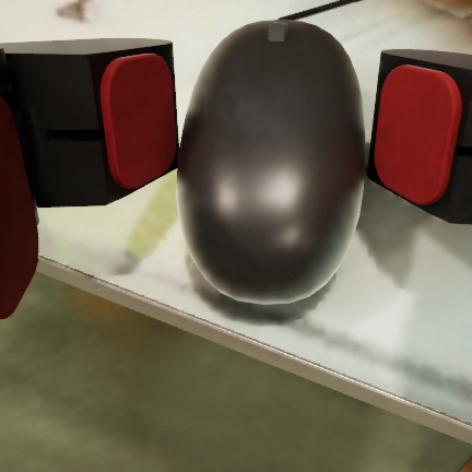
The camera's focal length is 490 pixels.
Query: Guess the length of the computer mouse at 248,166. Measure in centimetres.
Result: 9.1 centimeters.
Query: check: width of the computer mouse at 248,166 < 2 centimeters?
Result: No.
